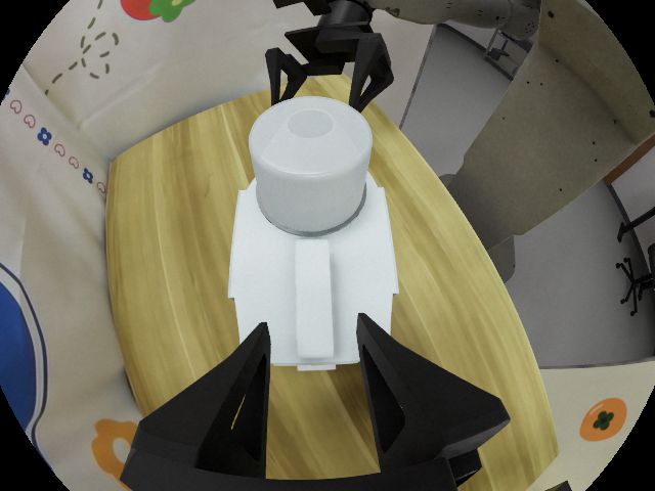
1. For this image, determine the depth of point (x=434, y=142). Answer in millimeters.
1434
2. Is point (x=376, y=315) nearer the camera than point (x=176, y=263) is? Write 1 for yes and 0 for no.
1
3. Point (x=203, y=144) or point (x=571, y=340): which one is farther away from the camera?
point (x=571, y=340)
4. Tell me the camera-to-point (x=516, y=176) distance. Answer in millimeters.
298
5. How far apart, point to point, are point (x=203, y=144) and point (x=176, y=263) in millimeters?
235
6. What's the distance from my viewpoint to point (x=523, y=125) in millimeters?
244
